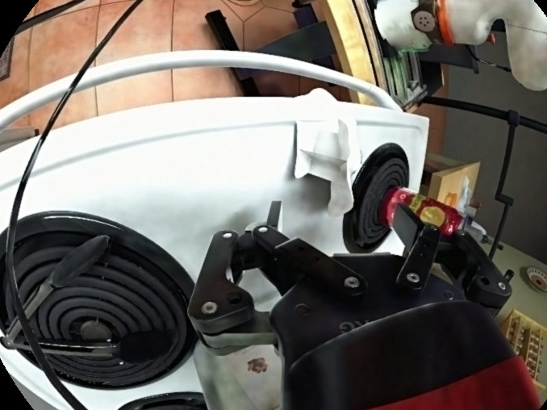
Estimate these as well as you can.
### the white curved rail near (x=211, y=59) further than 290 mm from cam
no

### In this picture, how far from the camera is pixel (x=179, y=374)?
~216 mm

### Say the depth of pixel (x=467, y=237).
~93 mm

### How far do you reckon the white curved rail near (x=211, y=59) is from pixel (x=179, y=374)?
~373 mm

